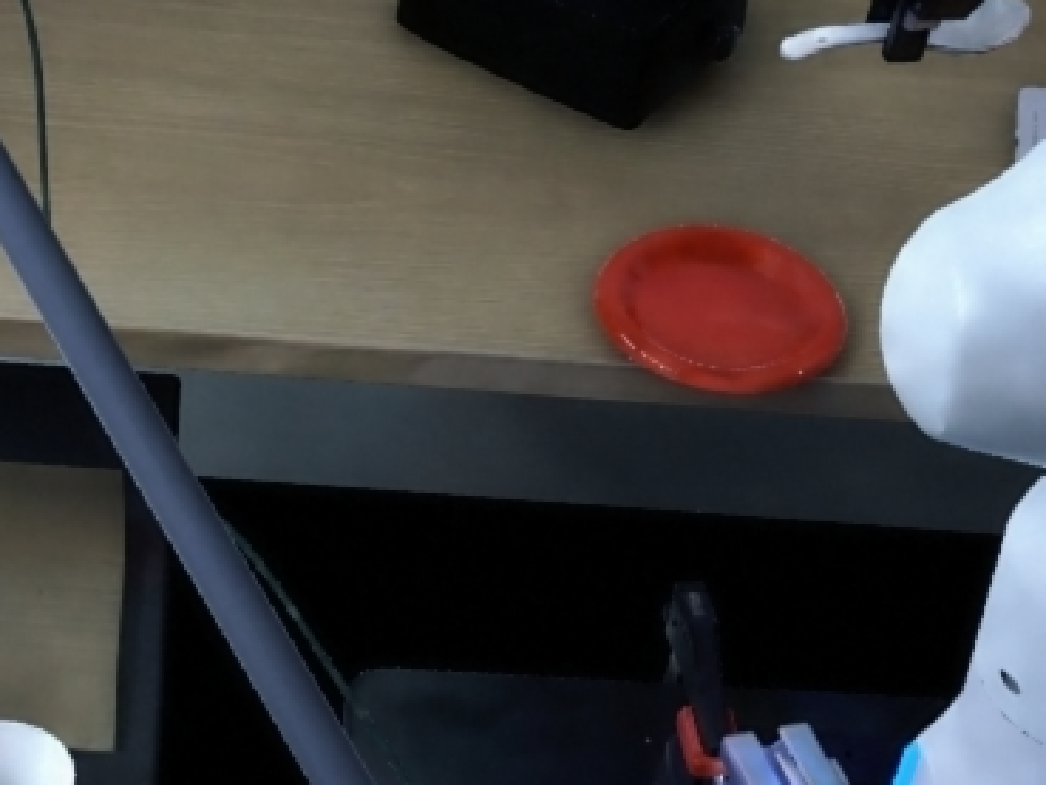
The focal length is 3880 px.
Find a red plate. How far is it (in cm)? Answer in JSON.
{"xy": [704, 327], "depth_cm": 207.9}
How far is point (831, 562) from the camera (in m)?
3.115
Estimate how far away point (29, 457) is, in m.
2.299
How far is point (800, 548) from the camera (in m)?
3.126
